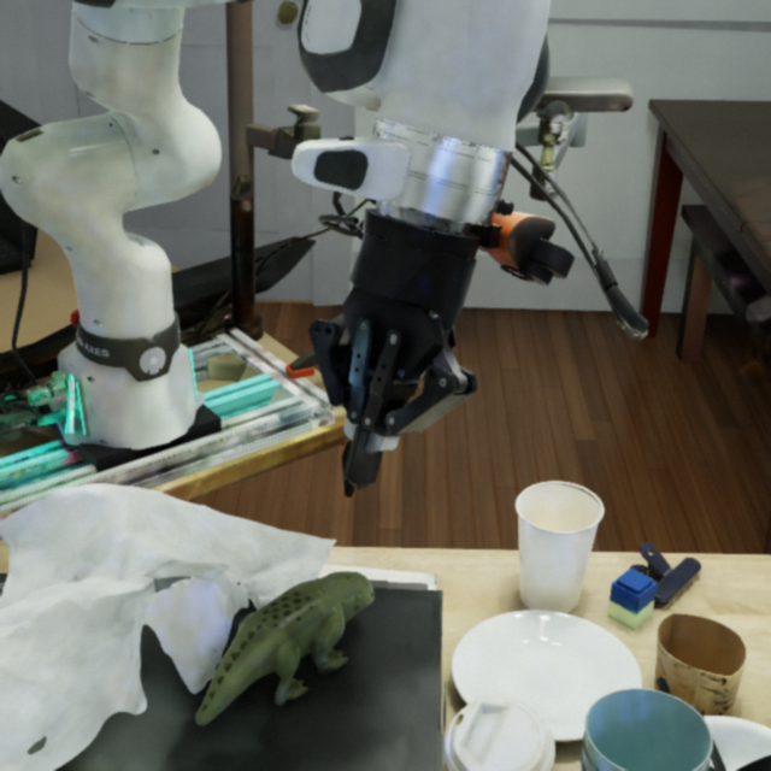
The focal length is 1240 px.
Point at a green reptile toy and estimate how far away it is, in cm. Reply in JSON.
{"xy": [265, 652], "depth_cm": 80.1}
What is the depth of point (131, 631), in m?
0.842
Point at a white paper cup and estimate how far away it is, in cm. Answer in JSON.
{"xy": [547, 571], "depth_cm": 120.0}
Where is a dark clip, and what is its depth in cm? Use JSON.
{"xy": [669, 590], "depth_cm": 124.7}
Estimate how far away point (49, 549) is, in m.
0.939
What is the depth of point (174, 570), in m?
0.852
